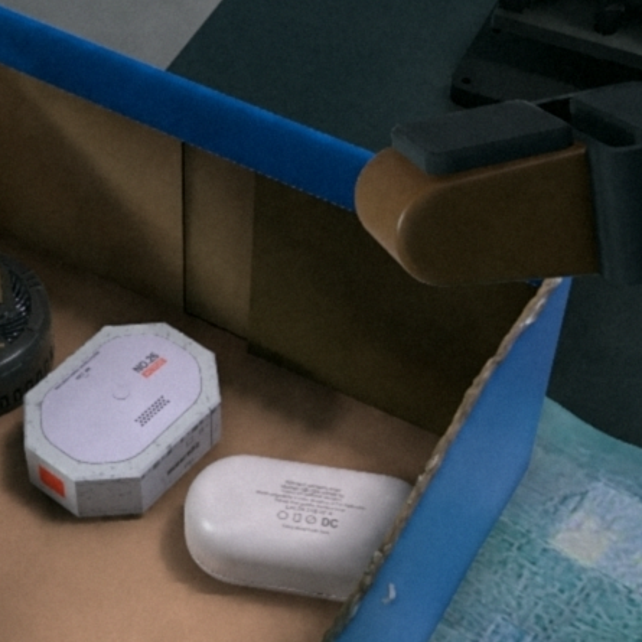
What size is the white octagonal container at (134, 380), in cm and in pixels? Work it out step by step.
True span ≈ 7.1 cm
Edges: (44, 491), (199, 343)
Span in pixels = √((199 - 44)² + (491 - 343)²) = 214 px
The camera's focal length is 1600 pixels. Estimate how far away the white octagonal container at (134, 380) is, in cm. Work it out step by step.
Distance = focal length × true span / span in pixels = 1600 × 7.1 / 214 = 53.1 cm
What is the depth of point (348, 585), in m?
0.476
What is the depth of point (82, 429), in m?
0.508
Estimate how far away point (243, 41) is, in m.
1.116
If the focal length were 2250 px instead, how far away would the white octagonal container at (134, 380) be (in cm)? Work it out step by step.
Distance = focal length × true span / span in pixels = 2250 × 7.1 / 214 = 74.6 cm
